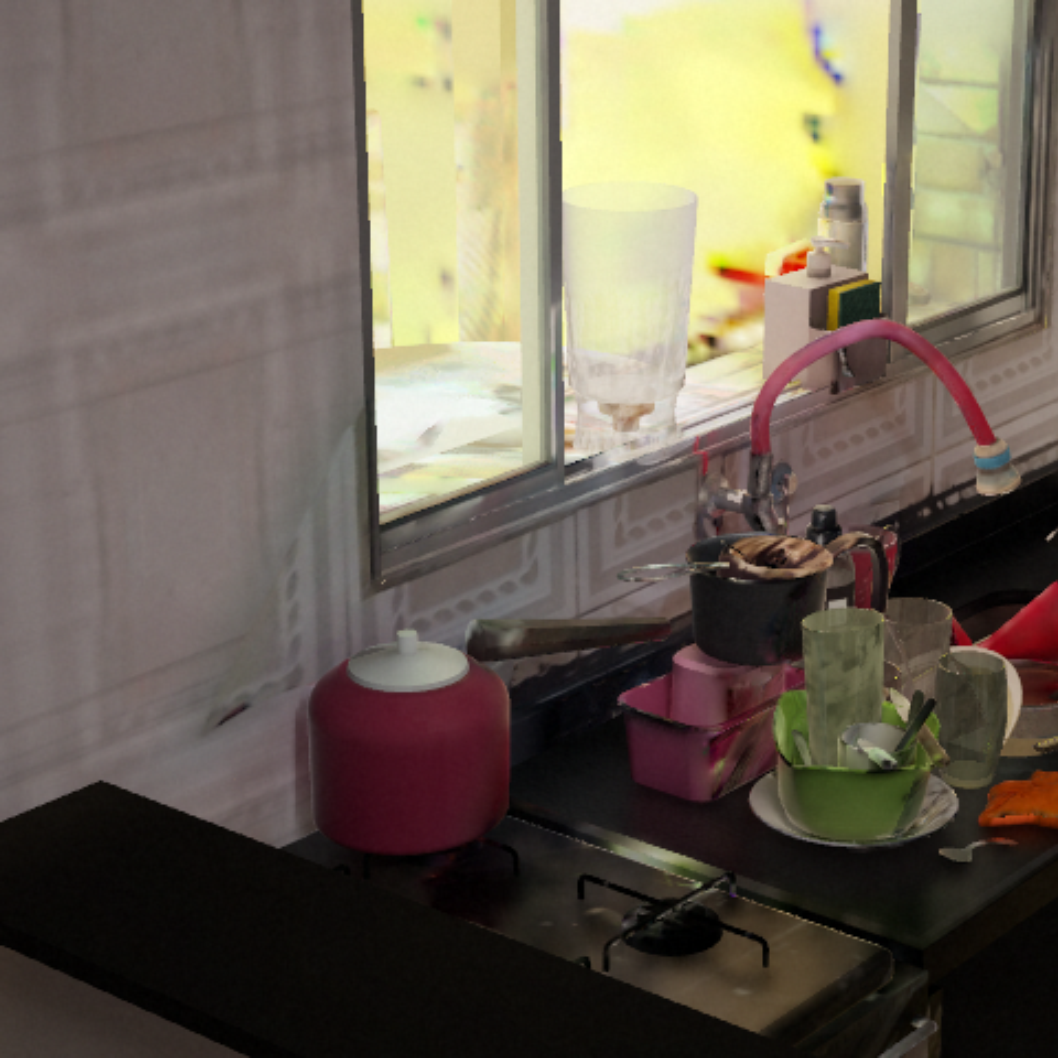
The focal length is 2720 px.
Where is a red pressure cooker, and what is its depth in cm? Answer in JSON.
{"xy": [373, 752], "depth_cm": 236.5}
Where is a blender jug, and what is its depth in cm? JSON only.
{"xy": [635, 378], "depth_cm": 282.4}
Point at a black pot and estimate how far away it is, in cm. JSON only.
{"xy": [761, 629], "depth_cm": 262.2}
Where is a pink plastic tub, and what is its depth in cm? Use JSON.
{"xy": [668, 748], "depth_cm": 262.3}
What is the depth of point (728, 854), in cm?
253.0
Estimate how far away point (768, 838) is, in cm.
256.2
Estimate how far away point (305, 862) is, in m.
2.161
